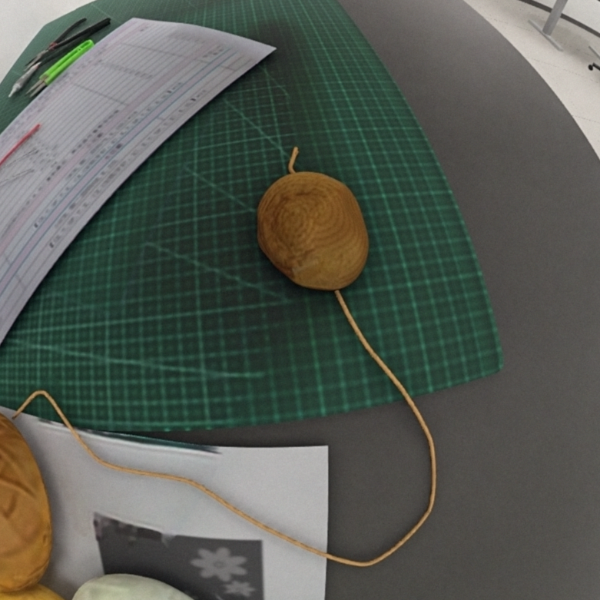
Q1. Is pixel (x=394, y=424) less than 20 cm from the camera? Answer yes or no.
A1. Yes.

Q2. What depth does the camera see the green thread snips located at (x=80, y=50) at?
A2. Around 20.5 cm.

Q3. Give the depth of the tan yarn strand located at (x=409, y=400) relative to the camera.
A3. Around 13.0 cm.

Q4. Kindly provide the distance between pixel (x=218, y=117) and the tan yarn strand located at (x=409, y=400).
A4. Around 19.4 cm.

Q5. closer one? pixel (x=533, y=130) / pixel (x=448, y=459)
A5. Pixel (x=448, y=459).

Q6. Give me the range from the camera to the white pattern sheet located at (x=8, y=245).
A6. Around 14.8 cm.

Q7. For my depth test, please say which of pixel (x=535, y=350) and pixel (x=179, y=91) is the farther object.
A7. Pixel (x=179, y=91).

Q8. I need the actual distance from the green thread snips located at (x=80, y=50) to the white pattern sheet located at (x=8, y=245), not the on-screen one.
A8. Around 23.7 cm.

